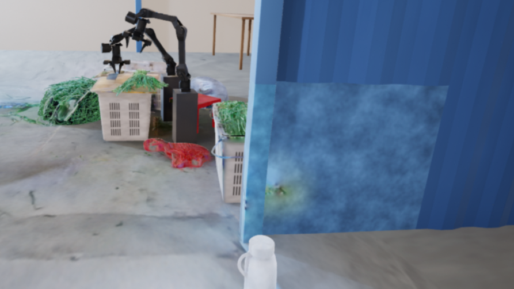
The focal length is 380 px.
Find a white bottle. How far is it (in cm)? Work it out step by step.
Position in the image: (259, 240)
Edges: (237, 261), (276, 261)
Apparent size = 276 - 237 = 39 px
Real size ≈ 11.6 cm
Depth = focal length * real size / apparent size = 380 * 11.6 / 39 = 113.0 cm
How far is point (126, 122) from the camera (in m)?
2.499
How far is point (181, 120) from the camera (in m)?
2.454
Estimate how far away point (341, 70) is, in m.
1.378
